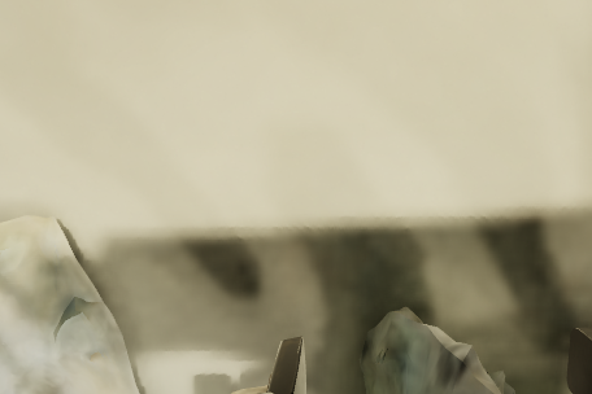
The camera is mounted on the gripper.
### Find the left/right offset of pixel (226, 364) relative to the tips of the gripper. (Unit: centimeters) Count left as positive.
7.1

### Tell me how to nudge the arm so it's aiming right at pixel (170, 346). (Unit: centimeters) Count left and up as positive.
[9.1, -0.4]

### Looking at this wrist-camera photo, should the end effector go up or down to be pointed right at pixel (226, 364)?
down

